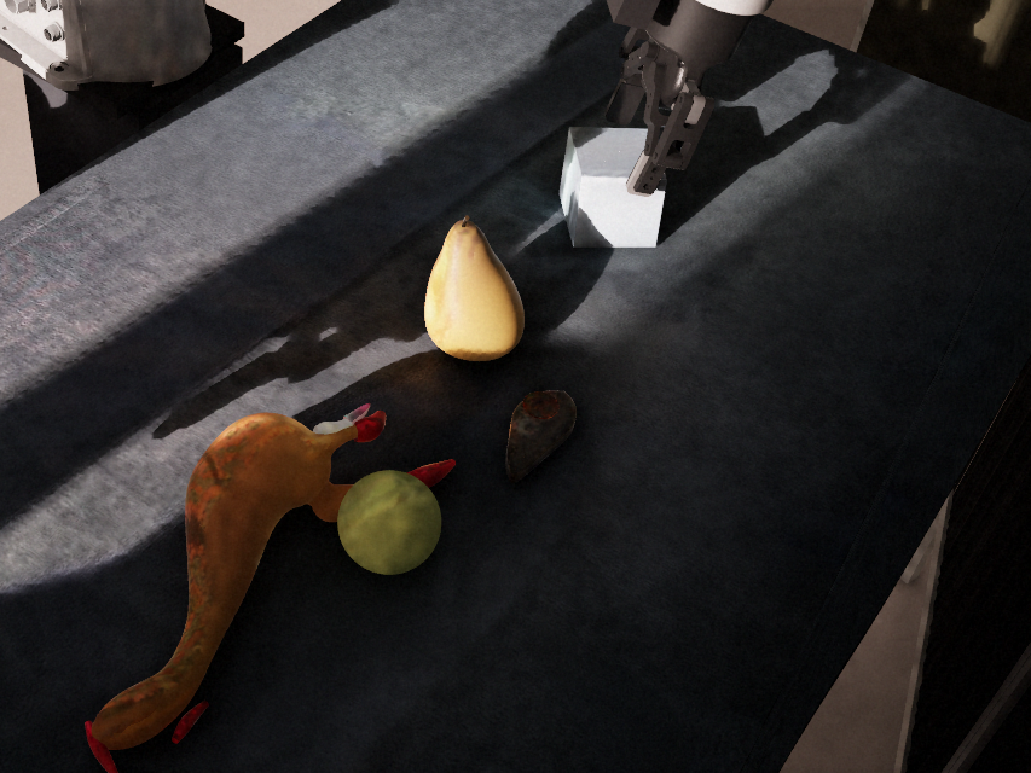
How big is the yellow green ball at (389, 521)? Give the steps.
Real span ≈ 6.5 cm
Edges: (389, 470), (389, 574)
Span in the image = 574 - 470 = 104 px
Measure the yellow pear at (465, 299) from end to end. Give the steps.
Real span ≈ 8.6 cm
Edges: (438, 256), (501, 356)
Span in the image = sqrt((501 - 438)^2 + (356 - 256)^2) = 118 px
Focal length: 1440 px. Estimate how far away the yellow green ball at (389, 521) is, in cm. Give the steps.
Distance = focal length * real span / span in the image = 1440 * 6.5 / 104 = 90.0 cm
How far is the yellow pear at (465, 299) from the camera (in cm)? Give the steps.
Distance = focal length * real span / span in the image = 1440 * 8.6 / 118 = 104.9 cm
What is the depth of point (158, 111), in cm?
126.6
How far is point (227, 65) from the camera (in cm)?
132.2
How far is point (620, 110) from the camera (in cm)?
116.9
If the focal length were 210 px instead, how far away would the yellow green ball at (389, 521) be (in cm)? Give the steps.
Distance = focal length * real span / span in the image = 210 * 6.5 / 104 = 13.1 cm
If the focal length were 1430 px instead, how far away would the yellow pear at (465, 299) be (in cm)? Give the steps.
Distance = focal length * real span / span in the image = 1430 * 8.6 / 118 = 104.2 cm
